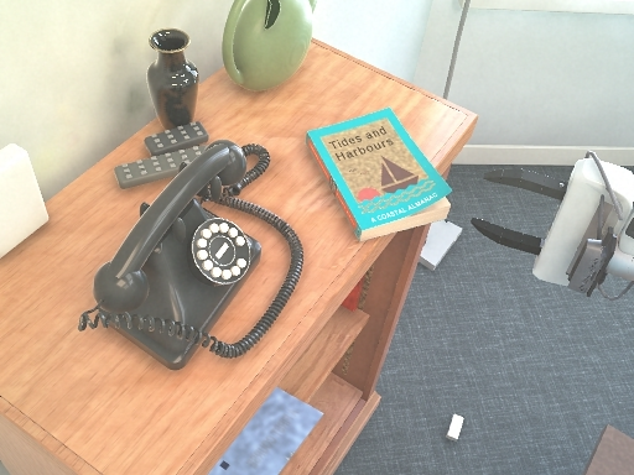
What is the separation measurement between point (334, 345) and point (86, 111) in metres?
0.789

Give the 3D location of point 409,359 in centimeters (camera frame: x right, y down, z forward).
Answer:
(27.3, 36.0, 202.5)

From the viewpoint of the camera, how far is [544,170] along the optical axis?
102.01 inches

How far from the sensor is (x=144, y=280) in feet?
2.347

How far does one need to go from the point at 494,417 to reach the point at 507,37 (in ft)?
3.815

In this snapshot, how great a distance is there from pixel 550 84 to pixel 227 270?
1.872m

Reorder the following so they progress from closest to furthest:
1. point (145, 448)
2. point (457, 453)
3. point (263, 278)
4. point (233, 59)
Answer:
point (145, 448) → point (263, 278) → point (233, 59) → point (457, 453)

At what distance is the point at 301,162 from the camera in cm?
99.0

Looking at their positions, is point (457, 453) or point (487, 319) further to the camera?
point (487, 319)

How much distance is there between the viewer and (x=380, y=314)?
61.29 inches

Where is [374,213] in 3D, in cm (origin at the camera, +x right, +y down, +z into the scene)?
(7.6, -3.2, 90.7)

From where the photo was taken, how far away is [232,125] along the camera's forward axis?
1026mm

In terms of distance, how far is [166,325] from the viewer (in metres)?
0.750

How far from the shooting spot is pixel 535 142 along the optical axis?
2.530 metres

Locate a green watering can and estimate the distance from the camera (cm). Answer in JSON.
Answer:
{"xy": [281, 26], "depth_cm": 100.6}

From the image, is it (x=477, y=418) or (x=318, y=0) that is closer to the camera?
(x=318, y=0)

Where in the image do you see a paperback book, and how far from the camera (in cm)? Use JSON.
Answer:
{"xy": [406, 189], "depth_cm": 93.0}

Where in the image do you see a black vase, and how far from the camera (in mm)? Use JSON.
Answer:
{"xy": [177, 104], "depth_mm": 952}

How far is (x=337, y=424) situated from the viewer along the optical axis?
177.4cm

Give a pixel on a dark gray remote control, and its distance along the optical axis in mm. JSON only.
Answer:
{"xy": [192, 130], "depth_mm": 987}

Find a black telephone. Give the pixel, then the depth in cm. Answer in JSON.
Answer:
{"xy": [117, 292], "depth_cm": 69.1}

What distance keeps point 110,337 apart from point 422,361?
137.8cm
